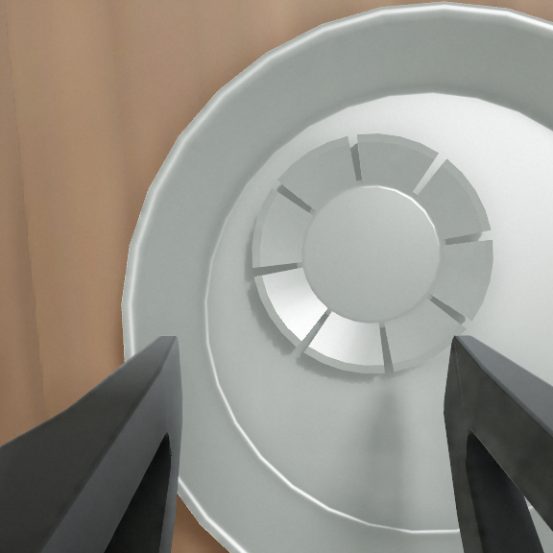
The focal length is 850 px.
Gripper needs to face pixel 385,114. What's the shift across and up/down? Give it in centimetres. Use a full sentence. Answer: Centering the claw on pixel 385,114 means moving it 1 cm to the right and 2 cm up.
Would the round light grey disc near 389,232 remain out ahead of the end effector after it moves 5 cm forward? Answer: No
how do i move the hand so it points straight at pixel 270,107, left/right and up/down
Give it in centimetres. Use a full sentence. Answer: For the TCP to aim directly at pixel 270,107, the required in-plane correction is 1 cm to the left and 3 cm up.
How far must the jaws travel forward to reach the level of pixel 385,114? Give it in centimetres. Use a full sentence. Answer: Moving straight along its axis, the tool tip reaches the level of pixel 385,114 after 5 cm.
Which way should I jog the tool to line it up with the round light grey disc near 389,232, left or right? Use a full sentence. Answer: Relative to the gripper, the round light grey disc near 389,232 is on the right.
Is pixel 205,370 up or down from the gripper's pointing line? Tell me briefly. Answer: Go down.
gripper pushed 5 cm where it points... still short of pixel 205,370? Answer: No
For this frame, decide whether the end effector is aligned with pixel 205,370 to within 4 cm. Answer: Yes
